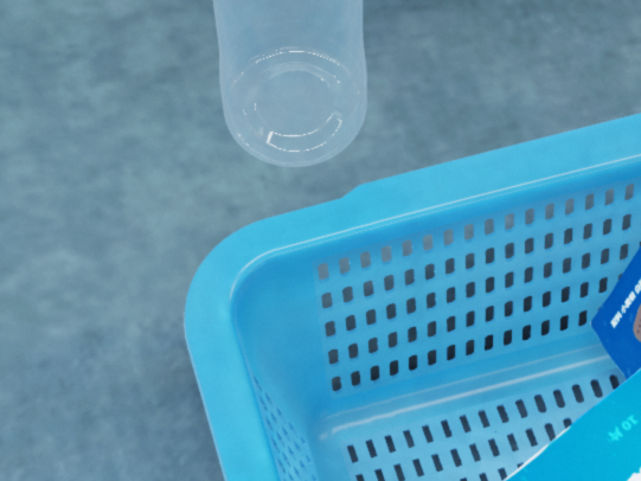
> How far is the blue basket at pixel (247,369) from where the picture was taken in inches?
~25.2in
> What is the depth value of the clear water bottle at pixel (301,52) in inches?
~28.1in
> Less than 8.1in from the camera: is that where the point at (570,472) is? Write 1 for yes and 0 for no.
0
> Estimate how far from the lens the point at (139,340) is. [inches]
~29.9in
> Estimate the distance from the camera to the point at (319,437). [inches]
~28.9in
